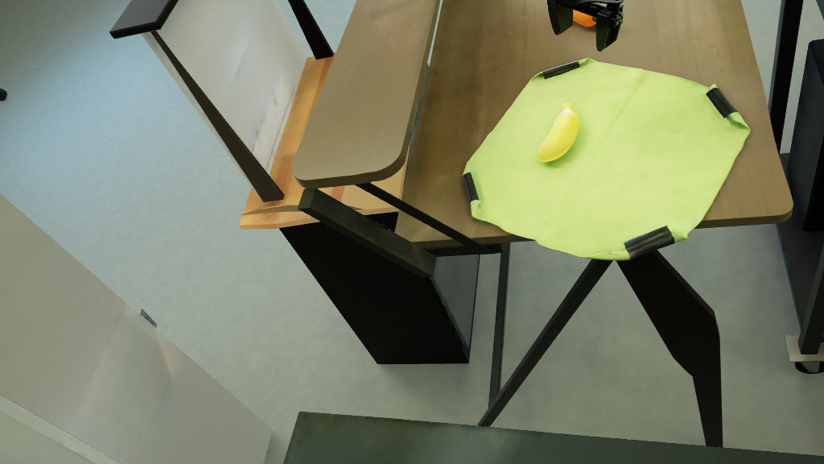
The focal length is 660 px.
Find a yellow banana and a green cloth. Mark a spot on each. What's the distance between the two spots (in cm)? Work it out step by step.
Yellow banana: at (567, 128), depth ≈ 80.4 cm
Green cloth: at (673, 160), depth ≈ 75.7 cm
Offset across the image ≈ 11.9 cm
Depth offset = 80.4 − 75.7 = 4.7 cm
Total distance = √(offset across the image² + depth offset²) = √(11.9² + 4.7²) = 12.8 cm
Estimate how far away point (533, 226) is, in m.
0.759
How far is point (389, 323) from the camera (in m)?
1.399
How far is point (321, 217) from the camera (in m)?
0.739
